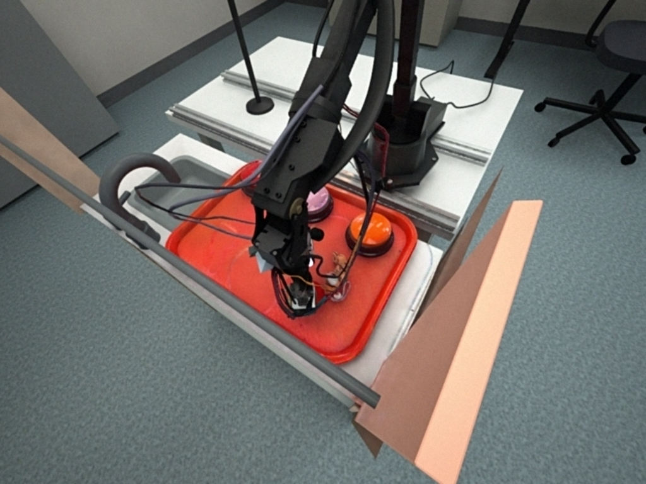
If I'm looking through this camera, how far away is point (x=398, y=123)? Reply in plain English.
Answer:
The depth is 0.487 meters.
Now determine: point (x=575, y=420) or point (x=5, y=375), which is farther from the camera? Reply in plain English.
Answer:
Point (x=5, y=375) is the more distant one.
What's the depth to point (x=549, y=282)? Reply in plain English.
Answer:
About 1.193 meters.
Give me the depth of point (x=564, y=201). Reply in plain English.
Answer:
1.417 meters, roughly.
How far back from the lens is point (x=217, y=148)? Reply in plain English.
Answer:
Close to 0.883 meters.
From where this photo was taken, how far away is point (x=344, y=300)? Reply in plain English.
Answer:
Looks like 0.440 meters.
